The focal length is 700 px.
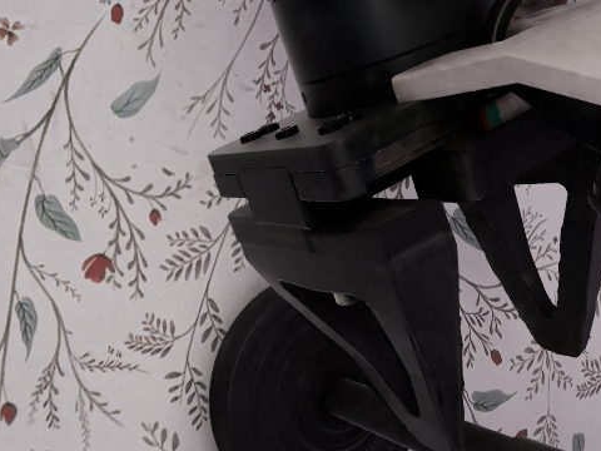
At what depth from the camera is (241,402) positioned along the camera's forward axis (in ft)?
0.993

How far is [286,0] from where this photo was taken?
0.556 ft

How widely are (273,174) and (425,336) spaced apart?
0.051 m

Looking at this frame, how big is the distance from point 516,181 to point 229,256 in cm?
14.5

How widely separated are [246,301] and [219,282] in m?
0.016

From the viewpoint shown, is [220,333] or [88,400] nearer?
[88,400]

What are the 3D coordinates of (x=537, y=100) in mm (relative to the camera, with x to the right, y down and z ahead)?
(52, -27, 156)

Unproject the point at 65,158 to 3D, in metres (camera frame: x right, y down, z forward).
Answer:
(-0.096, -0.027, 0.282)

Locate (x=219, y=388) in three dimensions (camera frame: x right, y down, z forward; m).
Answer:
(-0.035, 0.071, 0.304)

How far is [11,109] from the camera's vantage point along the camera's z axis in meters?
0.272

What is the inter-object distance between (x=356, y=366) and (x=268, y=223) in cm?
5.6

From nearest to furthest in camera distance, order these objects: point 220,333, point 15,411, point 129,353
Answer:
point 15,411 < point 129,353 < point 220,333

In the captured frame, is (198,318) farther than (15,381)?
Yes

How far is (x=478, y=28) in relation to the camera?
16.5cm

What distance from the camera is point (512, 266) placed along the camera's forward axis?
229 mm

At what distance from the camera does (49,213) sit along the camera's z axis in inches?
10.99

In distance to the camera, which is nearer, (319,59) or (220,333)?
(319,59)

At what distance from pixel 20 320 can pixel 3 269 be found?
0.021 m

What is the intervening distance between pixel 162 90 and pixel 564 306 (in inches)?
7.26

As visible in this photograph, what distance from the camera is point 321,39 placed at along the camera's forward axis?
0.167 m

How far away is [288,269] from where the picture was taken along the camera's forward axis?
7.18 inches

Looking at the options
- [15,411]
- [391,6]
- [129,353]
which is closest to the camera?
[391,6]

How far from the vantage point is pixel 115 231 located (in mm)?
292
